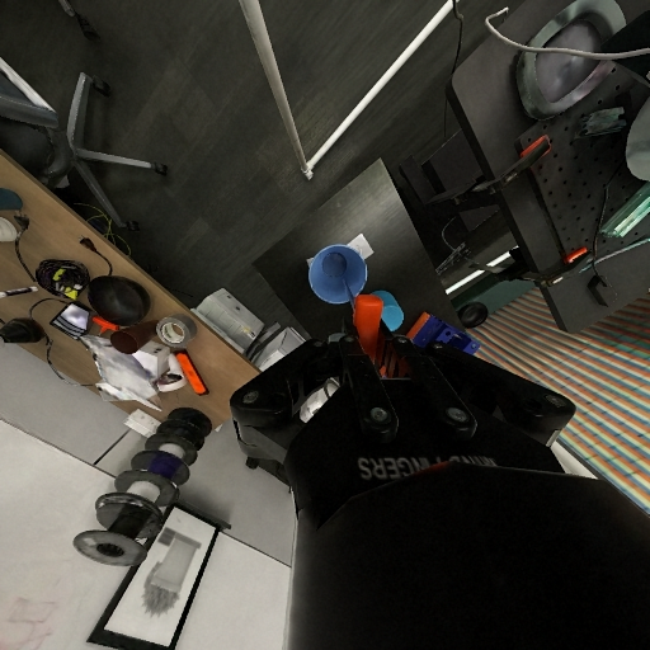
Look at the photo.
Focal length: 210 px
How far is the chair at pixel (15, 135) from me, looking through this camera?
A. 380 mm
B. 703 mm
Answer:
B
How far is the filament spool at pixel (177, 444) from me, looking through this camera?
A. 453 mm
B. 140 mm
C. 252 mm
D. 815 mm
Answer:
D
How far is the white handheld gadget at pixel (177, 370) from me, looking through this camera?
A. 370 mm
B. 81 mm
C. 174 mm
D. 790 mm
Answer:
D
